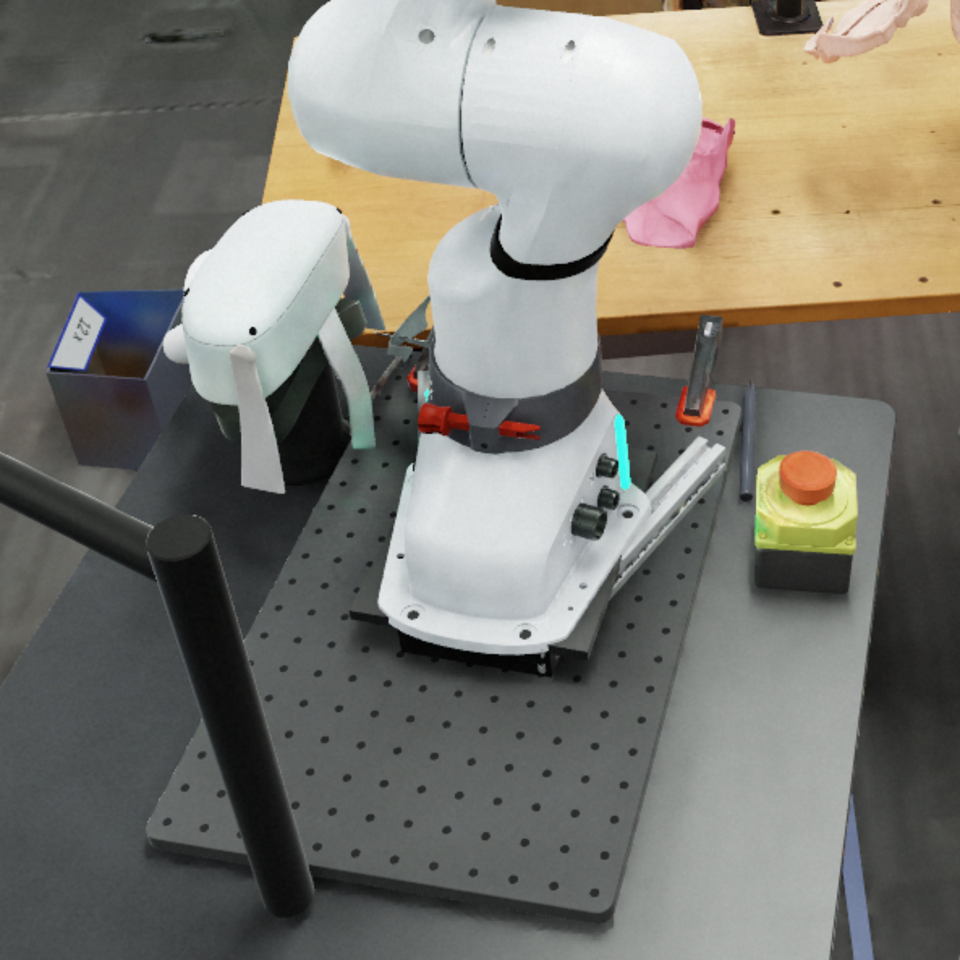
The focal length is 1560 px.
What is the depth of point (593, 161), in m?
0.894
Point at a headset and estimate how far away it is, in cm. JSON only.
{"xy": [263, 356], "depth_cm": 108.0}
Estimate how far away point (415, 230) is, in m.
1.546
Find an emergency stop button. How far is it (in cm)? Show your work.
Pixel: (819, 497)
Endpoints: (756, 520), (855, 523)
Apparent span = √((855 − 756)² + (523 − 520)²) = 99 px
Actual span ≈ 7.0 cm
Distance from the camera = focal length × actual span ÷ apparent span = 1560 × 7.0 ÷ 99 = 110.3 cm
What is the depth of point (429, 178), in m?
0.948
